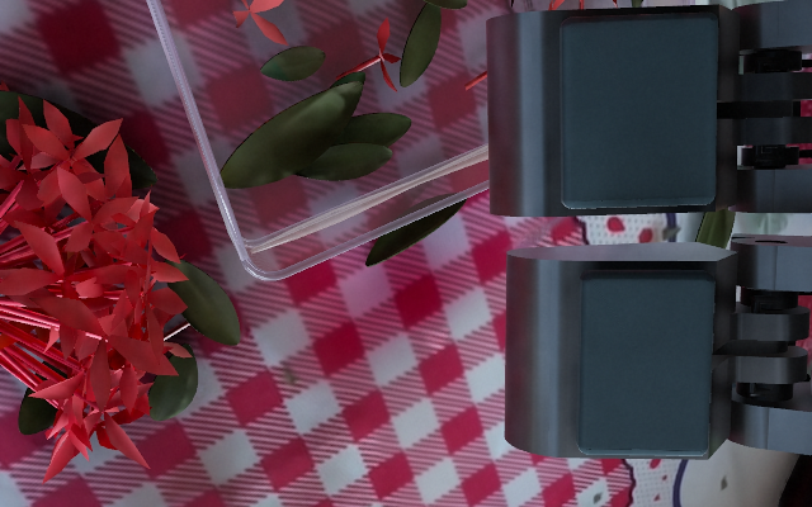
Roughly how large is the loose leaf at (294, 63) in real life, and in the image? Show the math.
Physical size ≈ 1.2 cm
Opposite edges: (263, 74), (324, 54)
Size in pixels = √((324 − 263)² + (74 − 54)²) = 64 px
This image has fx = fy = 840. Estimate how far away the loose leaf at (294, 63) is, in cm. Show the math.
Depth = focal length × physical size ÷ size in pixels = 840 × 1.2 ÷ 64 = 15.8 cm
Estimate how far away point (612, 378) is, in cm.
9.9
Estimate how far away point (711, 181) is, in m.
0.10
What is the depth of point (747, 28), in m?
0.11
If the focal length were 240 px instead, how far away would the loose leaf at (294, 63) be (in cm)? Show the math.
Depth = focal length × physical size ÷ size in pixels = 240 × 1.2 ÷ 64 = 4.5 cm
